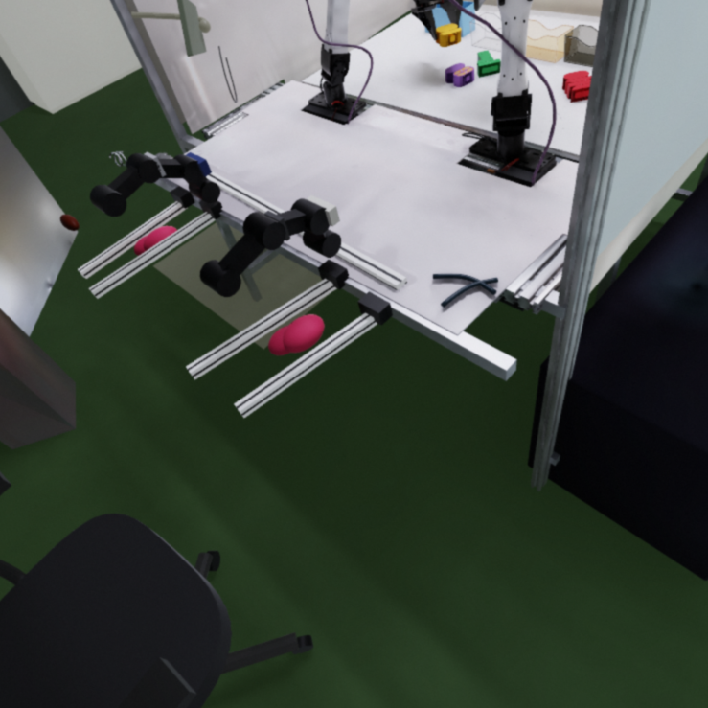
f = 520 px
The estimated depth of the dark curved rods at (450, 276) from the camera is 1.002m.
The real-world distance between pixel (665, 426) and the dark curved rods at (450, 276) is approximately 0.522m.
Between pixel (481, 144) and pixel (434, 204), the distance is 0.234m.
